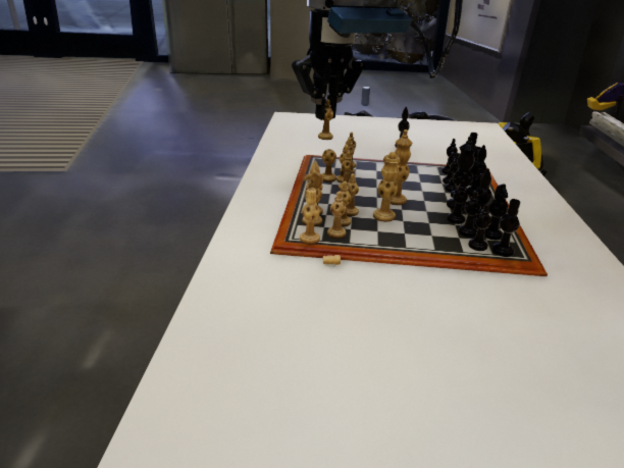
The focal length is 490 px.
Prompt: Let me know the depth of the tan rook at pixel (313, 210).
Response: It's 66.6 cm away.

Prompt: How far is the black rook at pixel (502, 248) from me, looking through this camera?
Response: It's about 67.6 cm away.

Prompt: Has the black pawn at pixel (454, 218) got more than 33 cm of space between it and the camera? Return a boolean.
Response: True

